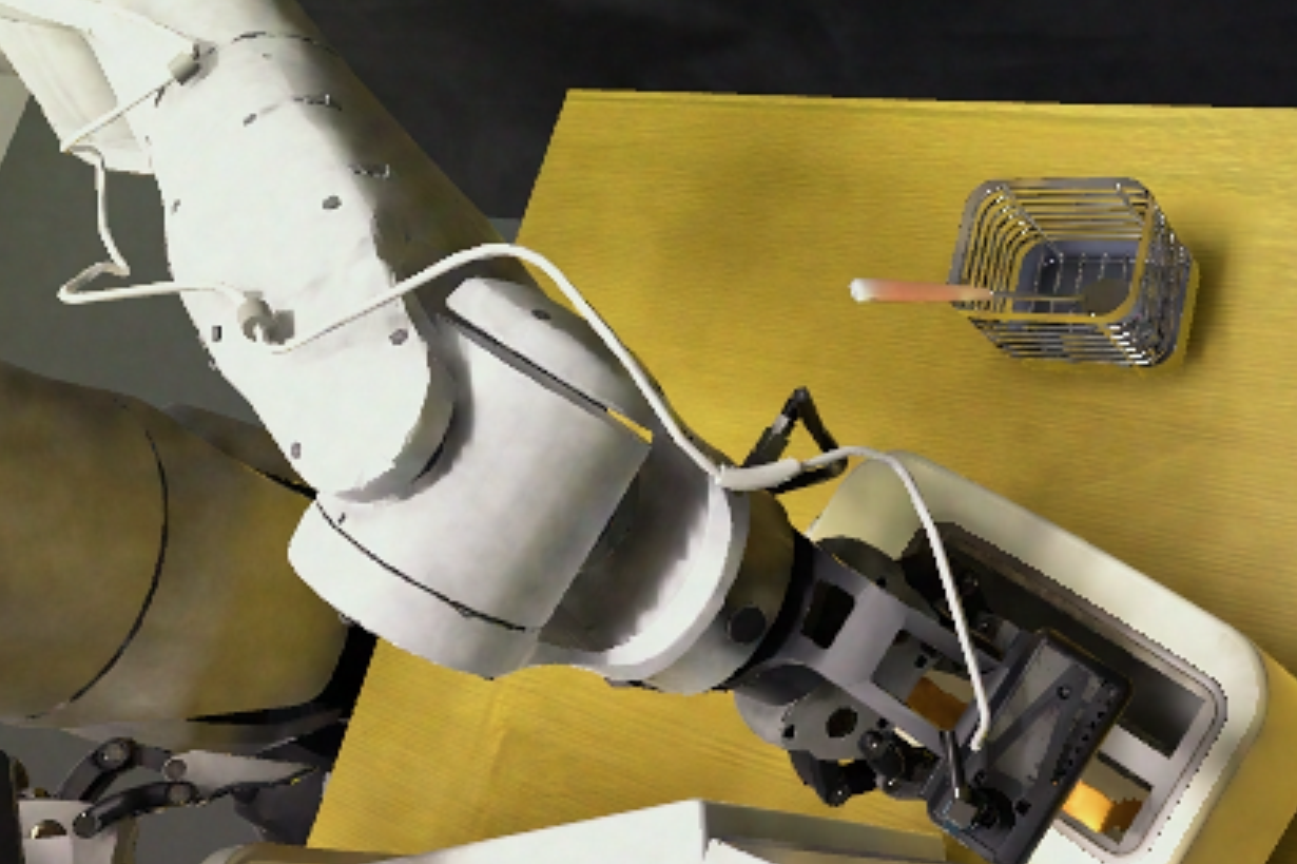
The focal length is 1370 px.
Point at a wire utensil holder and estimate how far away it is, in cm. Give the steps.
Position in the image: (1045, 270)
Opposite edges: (949, 276), (1198, 276)
Apparent size = 1198 - 949 = 249 px
Real size ≈ 13.9 cm
Depth = focal length × real size / apparent size = 1370 × 13.9 / 249 = 76.5 cm
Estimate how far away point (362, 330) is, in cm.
37.2
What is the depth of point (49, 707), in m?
0.862
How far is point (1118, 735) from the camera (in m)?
0.553
